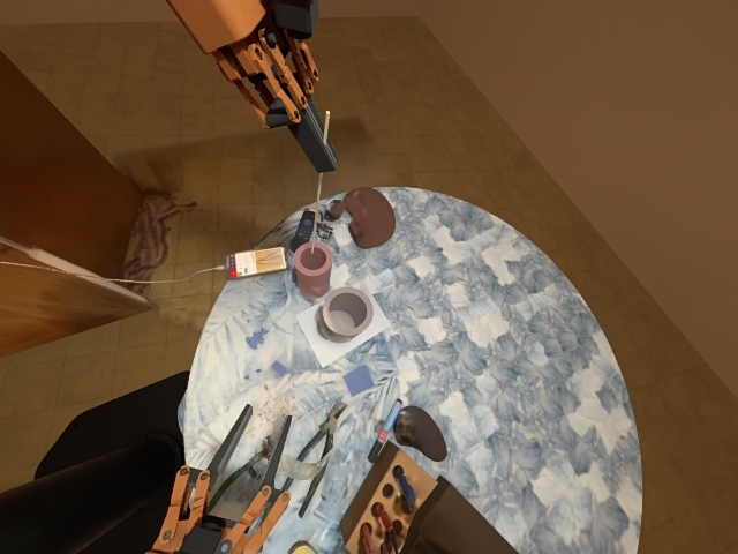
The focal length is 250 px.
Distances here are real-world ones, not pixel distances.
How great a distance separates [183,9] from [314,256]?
1.463ft

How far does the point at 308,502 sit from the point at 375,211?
2.357 feet

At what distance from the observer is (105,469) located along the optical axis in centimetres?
53.6

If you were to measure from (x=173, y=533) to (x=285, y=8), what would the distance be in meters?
0.392

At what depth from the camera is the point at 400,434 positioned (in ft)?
1.836

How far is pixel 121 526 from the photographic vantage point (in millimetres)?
675

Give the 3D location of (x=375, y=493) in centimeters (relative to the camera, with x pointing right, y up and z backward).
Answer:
(1.2, -40.7, -46.3)

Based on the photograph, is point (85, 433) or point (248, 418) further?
point (85, 433)

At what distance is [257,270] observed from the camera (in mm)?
647

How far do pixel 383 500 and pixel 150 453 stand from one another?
65.4 cm

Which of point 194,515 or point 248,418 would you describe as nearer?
point 194,515

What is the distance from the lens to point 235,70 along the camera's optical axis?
16.5 cm

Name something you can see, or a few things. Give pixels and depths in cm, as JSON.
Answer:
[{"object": "grey hollow cylinder", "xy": [346, 304], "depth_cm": 58.9}, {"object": "large purple square tile", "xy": [354, 384], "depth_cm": 59.2}, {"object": "black handled cutting pliers", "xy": [330, 427], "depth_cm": 53.5}, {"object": "smartphone", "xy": [242, 264], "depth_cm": 64.6}]

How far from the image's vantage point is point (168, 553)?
19.5cm

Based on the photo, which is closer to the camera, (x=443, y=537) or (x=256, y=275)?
(x=443, y=537)

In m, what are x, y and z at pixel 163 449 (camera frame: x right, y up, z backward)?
(-0.595, -0.499, -0.713)

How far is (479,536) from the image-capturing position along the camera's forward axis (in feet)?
1.593

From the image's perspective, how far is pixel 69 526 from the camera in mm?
428
